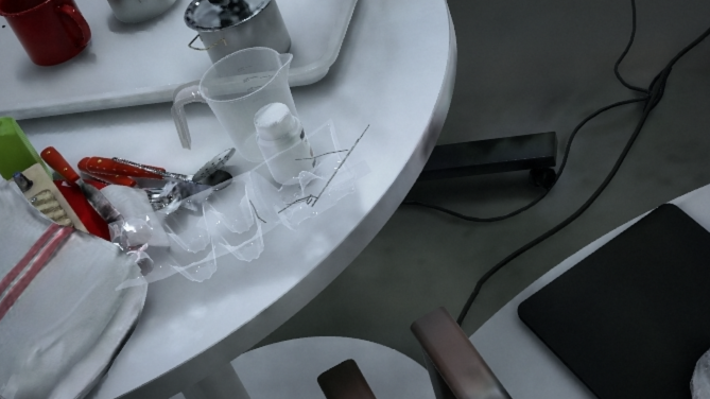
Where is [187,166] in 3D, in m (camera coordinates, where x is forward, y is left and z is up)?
(1.197, 0.168, 0.034)

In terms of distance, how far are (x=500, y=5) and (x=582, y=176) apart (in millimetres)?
620

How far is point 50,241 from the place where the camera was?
1040 mm

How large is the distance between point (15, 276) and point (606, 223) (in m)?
1.210

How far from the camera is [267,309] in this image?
39.71 inches

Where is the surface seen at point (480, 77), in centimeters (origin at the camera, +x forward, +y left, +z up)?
(241.3, -25.4, 24.6)

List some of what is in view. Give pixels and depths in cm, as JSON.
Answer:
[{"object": "white jar", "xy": [290, 138], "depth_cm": 108.7}, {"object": "white towel", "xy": [51, 324], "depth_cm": 99.5}]

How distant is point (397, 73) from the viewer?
3.953ft

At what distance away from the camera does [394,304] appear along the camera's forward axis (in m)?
2.013

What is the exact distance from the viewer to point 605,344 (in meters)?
1.273

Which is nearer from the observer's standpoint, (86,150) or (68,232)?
(68,232)

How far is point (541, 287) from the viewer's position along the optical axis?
53.19 inches

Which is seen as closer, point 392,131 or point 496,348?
point 392,131

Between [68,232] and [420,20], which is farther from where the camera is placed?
[420,20]

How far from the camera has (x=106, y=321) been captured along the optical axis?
1017mm

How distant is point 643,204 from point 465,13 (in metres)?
0.770

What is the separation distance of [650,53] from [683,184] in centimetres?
38.8

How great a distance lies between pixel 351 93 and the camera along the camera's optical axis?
1203 millimetres
